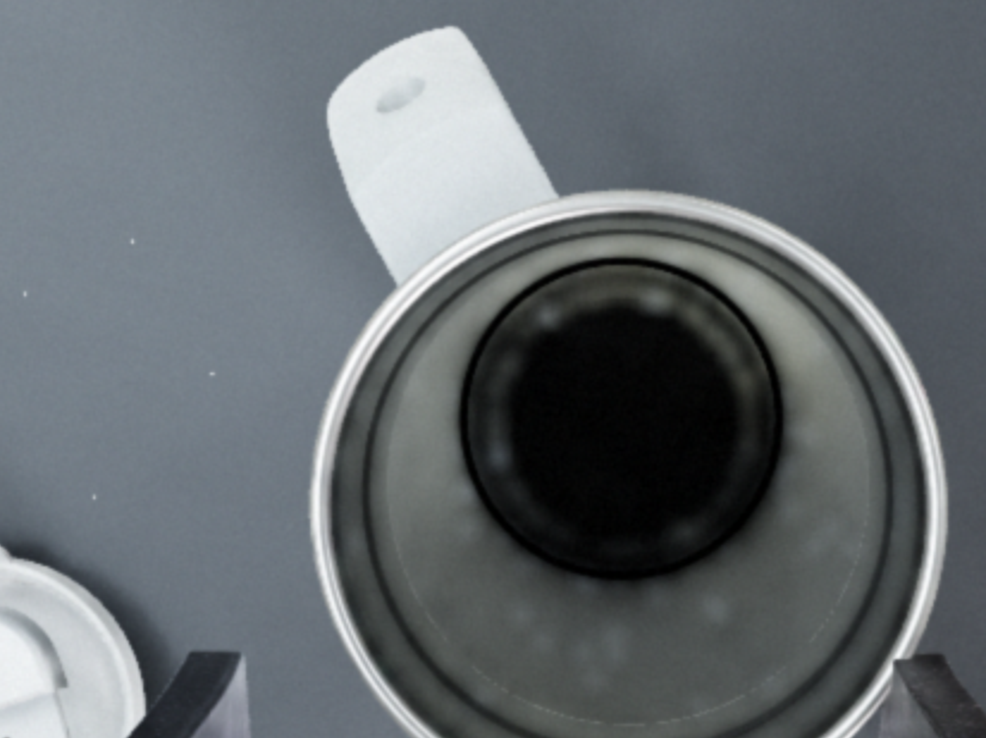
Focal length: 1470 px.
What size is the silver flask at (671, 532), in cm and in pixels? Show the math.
Physical size ≈ 8.3 cm
Edge pixels: (355, 339), (892, 668)
Apparent size = √((892 - 355)² + (668 - 339)²) = 630 px
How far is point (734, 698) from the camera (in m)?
0.238
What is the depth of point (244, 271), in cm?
41.5
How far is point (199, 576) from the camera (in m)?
0.427
